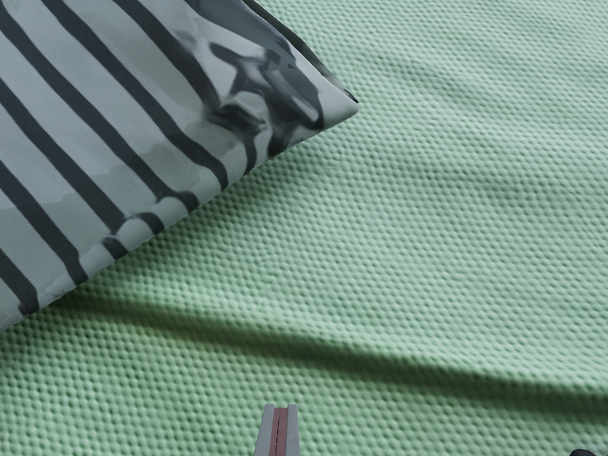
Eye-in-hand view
Operator: Relative to the gripper, how far over to the left or right is pixel (226,138)? Tell me briefly.
Robot: 41mm left.
Operator: Along the gripper's forward direction, how far do the fingertips have left to pixel (226,138)? Tell me briefly.
Robot: 153mm.
Operator: Relative to the hand, does pixel (24,158) fall on the left or right? Tell me briefly.
Robot: Left, no doubt.
Operator: wrist camera vertical offset from the gripper axis to pixel (226,138)
Tell me briefly.
Robot: 111mm up in the tool frame.
